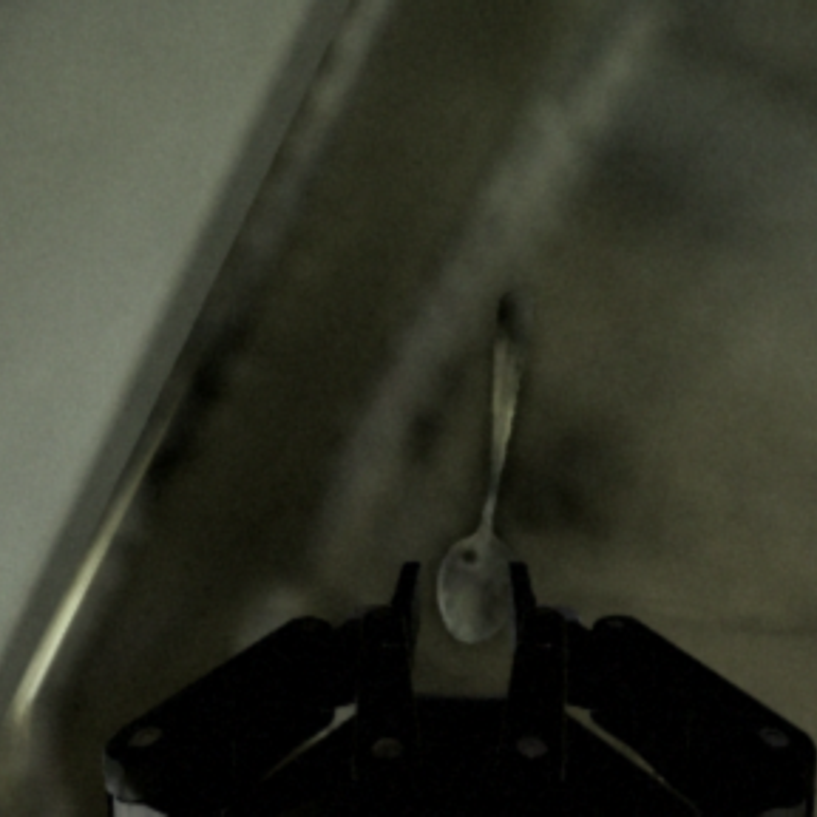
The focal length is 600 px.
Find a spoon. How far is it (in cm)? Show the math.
Position in the image: (463, 608)
Edges: (466, 640), (516, 289)
Size in pixels = √((516 − 466)² + (640 − 289)²) = 355 px
True size ≈ 15.5 cm
Depth = focal length × true size / size in pixels = 600 × 15.5 / 355 = 26.2 cm
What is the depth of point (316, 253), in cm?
16.3
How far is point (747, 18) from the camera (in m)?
0.233
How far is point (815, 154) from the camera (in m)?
0.234
